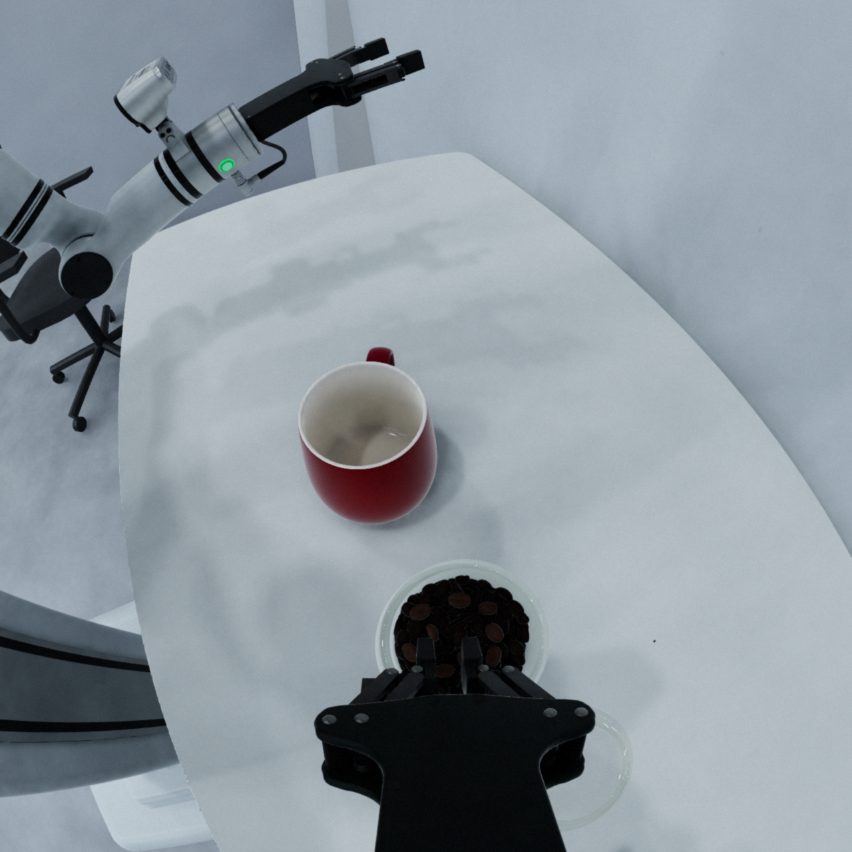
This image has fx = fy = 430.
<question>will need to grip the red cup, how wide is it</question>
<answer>0.085 meters</answer>
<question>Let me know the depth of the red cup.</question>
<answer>0.322 meters</answer>
